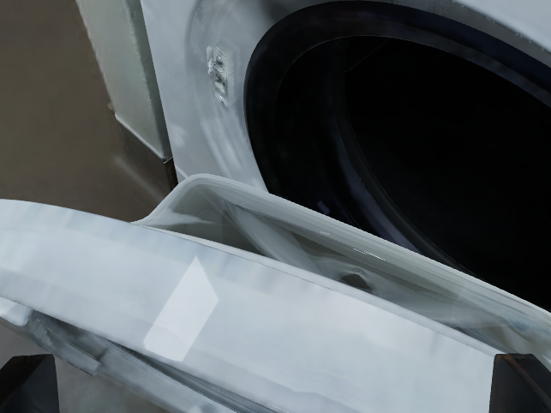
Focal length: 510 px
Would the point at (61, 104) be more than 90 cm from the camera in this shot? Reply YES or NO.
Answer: YES
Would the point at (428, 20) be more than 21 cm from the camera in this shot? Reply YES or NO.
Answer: YES
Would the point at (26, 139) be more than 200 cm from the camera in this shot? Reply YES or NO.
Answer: NO
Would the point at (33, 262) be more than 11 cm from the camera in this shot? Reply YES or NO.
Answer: YES
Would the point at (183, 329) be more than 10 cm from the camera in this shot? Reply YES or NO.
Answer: YES
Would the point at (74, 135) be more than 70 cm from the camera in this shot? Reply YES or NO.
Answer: YES
